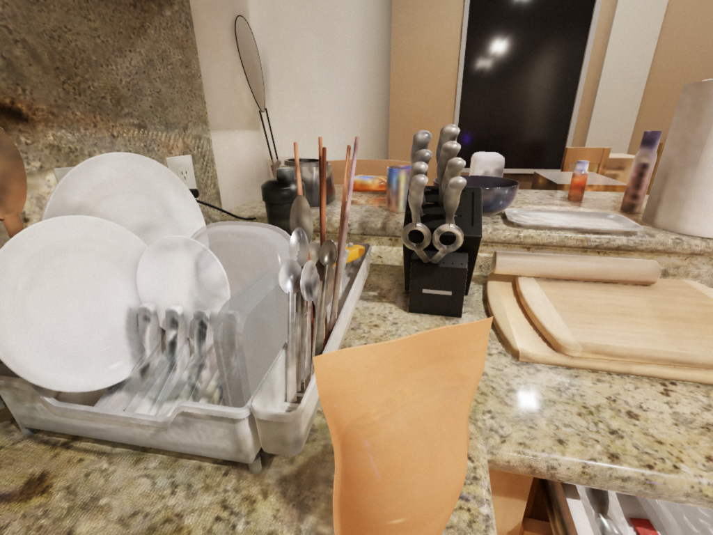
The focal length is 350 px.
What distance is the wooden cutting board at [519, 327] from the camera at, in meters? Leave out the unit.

0.570

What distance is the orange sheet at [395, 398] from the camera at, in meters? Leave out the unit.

0.238

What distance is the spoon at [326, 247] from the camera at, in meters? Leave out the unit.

0.418

